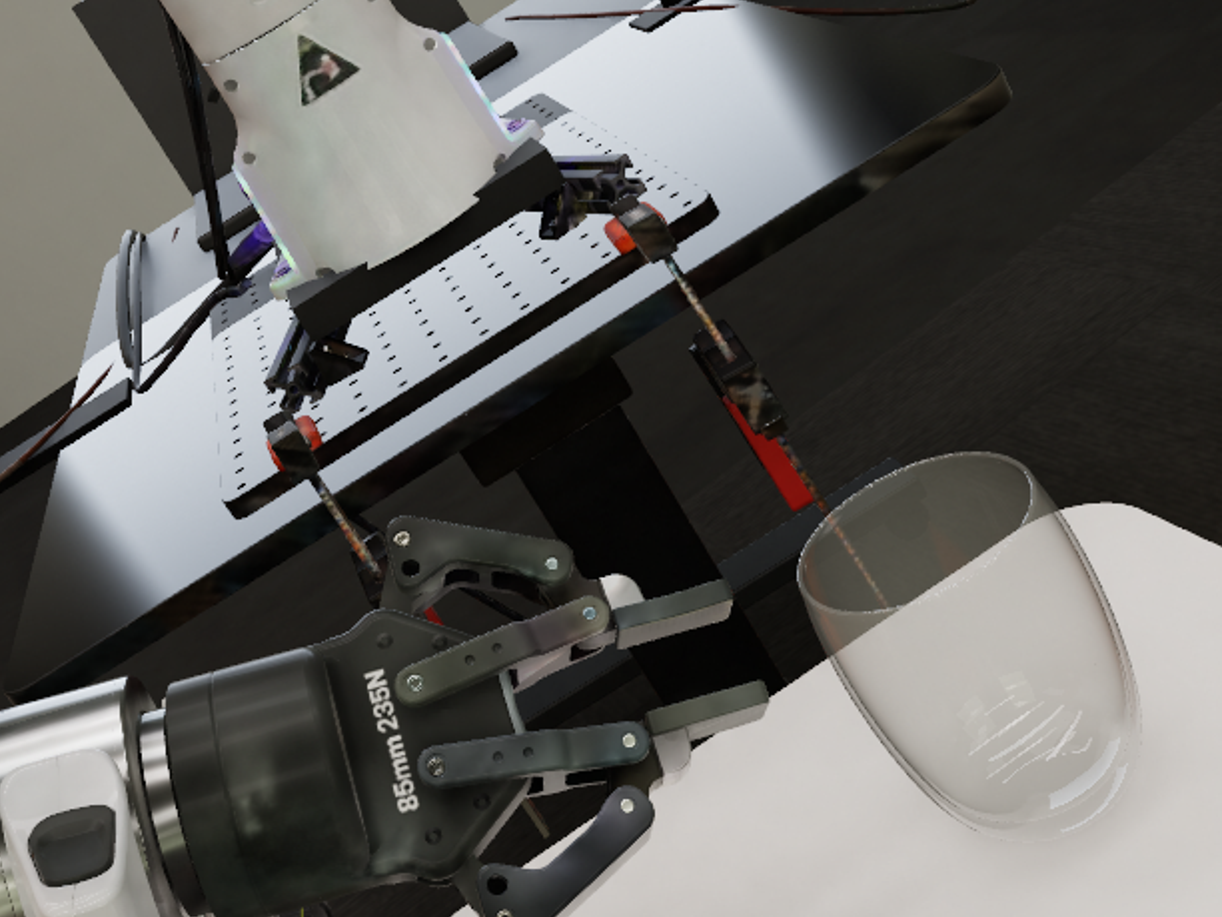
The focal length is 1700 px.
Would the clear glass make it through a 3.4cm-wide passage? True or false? false
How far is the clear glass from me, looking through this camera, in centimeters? about 50.7cm
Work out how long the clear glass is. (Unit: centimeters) about 12.8cm
